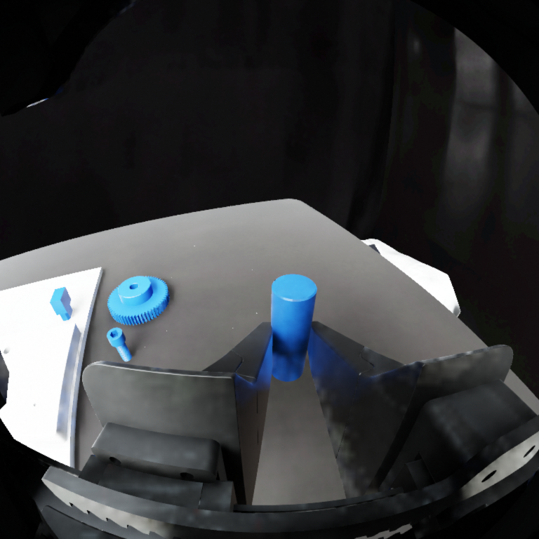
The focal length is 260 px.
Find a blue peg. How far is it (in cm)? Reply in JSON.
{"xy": [297, 295], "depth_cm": 8.8}
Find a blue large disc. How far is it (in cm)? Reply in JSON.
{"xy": [143, 299], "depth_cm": 22.0}
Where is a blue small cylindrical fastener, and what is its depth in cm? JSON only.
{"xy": [119, 340], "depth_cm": 16.4}
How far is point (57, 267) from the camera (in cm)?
29.0
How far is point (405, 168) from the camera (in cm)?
83.1
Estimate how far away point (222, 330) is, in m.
0.21
